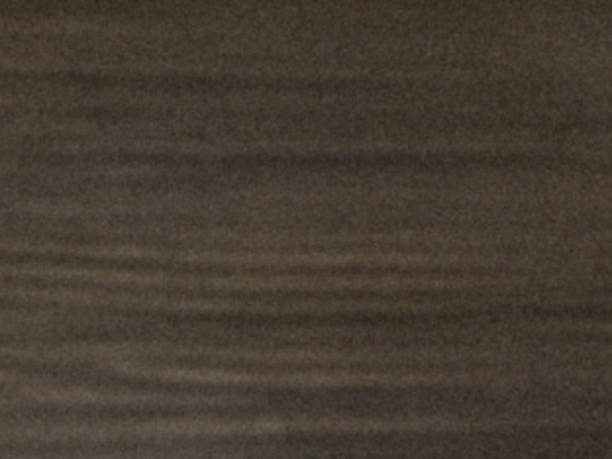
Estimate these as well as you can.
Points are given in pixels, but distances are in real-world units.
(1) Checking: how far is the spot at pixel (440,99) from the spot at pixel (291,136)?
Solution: Straight-line distance, the spot at pixel (440,99) to the spot at pixel (291,136): 0.035 m.
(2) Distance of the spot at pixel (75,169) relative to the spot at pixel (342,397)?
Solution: Between the spot at pixel (342,397) and the spot at pixel (75,169), the distance is 0.076 m.
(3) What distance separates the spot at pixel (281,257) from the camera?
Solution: The distance between the lens and the spot at pixel (281,257) is 0.267 m.
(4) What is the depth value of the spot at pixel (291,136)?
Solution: The distance between the camera and the spot at pixel (291,136) comes out to 0.273 m.
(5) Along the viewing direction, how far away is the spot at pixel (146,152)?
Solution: The camera sees the spot at pixel (146,152) at a depth of 0.273 m.
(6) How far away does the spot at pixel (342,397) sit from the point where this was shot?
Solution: The distance between the camera and the spot at pixel (342,397) comes out to 0.260 m.
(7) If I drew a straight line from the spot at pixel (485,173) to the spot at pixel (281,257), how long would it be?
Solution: The distance of the spot at pixel (485,173) from the spot at pixel (281,257) is about 0.049 m.
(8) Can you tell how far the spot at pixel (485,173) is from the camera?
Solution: In this image, the depth of the spot at pixel (485,173) is roughly 0.272 m.
